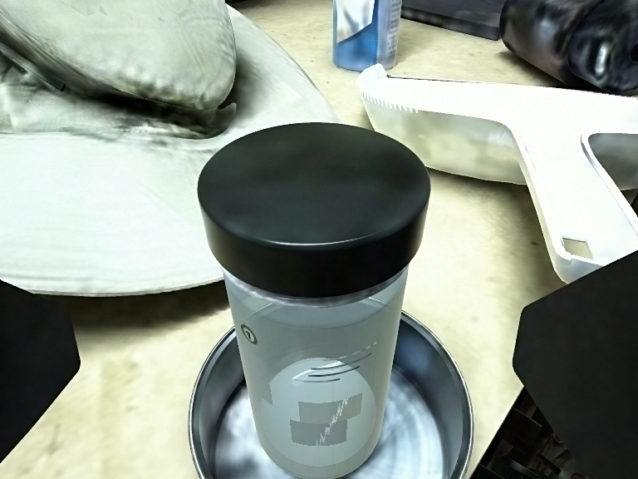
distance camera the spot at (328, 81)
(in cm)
43.1 cm
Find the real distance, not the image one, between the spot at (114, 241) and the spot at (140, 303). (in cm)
3.8 cm
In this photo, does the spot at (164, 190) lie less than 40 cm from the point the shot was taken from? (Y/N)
Y
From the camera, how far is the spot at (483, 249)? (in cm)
23.9 cm
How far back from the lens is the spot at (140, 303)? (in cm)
20.9 cm
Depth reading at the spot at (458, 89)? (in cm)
39.1 cm
